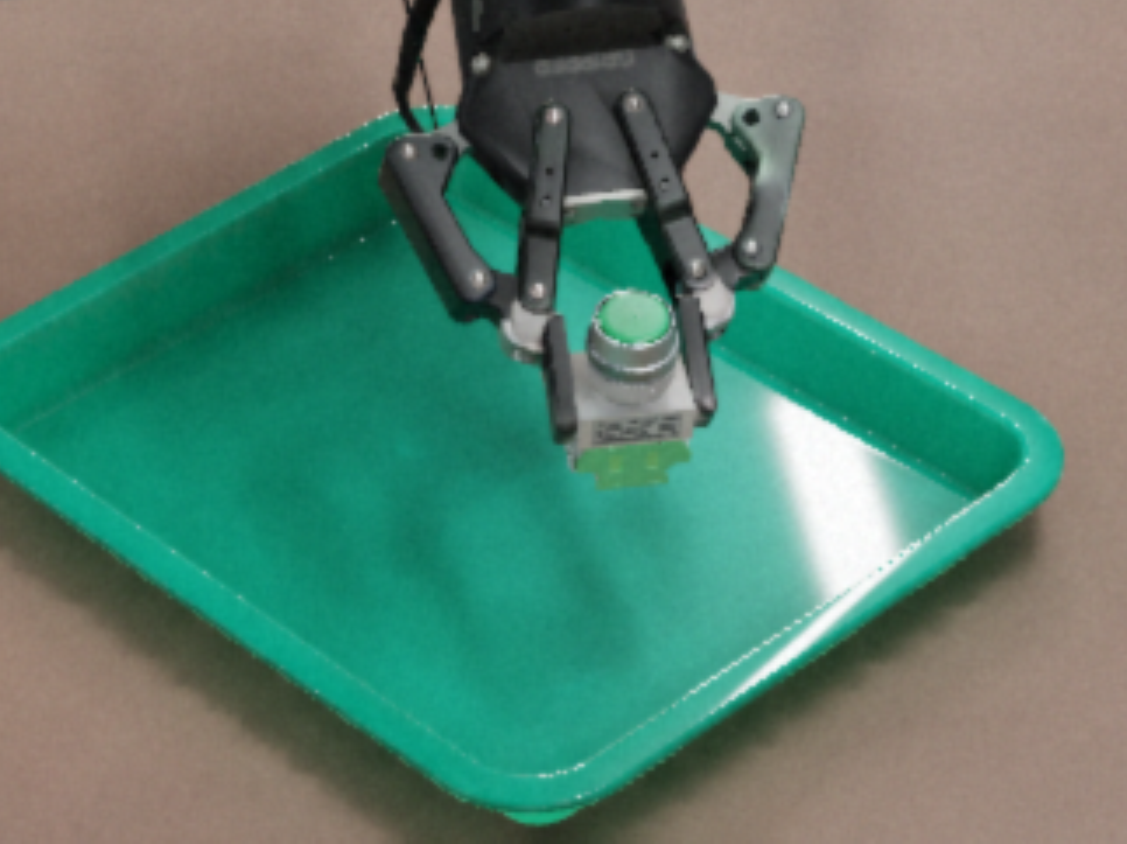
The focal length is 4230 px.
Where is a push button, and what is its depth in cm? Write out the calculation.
Position in the image: (614, 386)
Edges: (574, 386), (692, 395)
Span in the image = √((692 - 574)² + (395 - 386)²) = 118 px
Actual span ≈ 3.7 cm
Distance = focal length · actual span / span in the image = 4230 · 3.7 / 118 = 132.6 cm
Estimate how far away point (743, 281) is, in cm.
134.1
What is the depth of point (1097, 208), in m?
1.58
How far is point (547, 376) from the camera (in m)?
1.32
